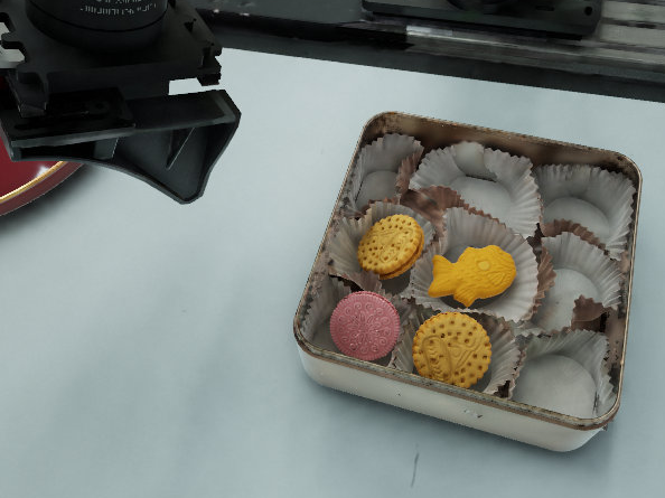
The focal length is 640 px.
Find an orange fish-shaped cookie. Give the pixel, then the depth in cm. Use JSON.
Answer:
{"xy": [471, 269], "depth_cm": 41.9}

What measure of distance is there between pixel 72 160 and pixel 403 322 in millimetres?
229

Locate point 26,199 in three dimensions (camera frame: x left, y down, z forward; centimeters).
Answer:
(23.4, -3.8, 49.0)

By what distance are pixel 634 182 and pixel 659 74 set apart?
0.180 meters

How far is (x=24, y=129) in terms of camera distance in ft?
0.822

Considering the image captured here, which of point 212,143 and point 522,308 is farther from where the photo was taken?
point 522,308

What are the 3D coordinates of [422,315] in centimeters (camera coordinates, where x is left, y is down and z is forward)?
(-5.7, 4.2, 40.4)

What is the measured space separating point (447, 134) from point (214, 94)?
0.201 m

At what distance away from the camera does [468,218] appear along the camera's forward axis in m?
0.445

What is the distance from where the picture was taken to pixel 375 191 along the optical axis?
0.482 m

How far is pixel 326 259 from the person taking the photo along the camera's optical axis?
43.0 centimetres

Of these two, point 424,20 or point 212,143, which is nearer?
point 212,143

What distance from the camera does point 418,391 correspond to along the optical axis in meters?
0.361

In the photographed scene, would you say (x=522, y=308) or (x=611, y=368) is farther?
(x=522, y=308)

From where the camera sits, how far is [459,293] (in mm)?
414

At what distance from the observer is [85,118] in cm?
26.3

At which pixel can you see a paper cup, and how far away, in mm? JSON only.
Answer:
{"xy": [586, 212], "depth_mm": 461}

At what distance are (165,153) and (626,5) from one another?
1.469ft

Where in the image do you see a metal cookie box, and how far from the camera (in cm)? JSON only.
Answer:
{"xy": [527, 422], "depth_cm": 35.0}

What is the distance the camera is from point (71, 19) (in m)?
0.252
